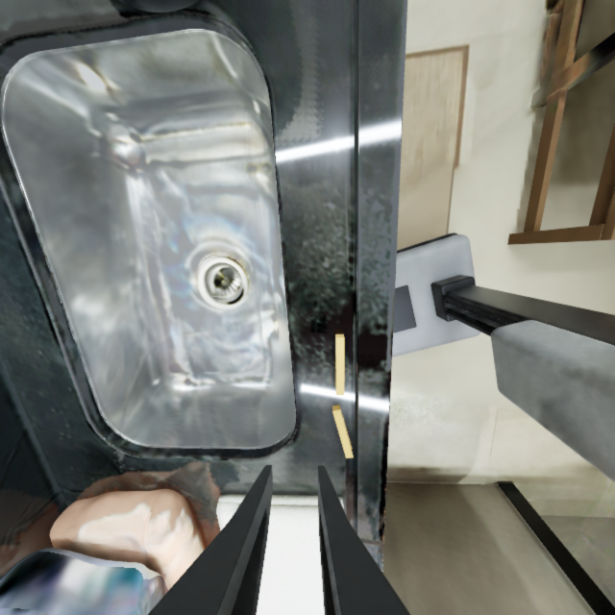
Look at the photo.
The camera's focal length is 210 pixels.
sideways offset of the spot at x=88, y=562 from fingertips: left 29.8 centimeters
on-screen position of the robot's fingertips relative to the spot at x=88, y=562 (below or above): above
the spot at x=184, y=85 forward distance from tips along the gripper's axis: 24.8 centimeters
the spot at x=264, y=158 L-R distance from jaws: left 6.7 centimeters
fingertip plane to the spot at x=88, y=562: 13.3 centimeters
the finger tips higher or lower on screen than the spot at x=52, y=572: higher
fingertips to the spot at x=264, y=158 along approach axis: 32.2 centimeters
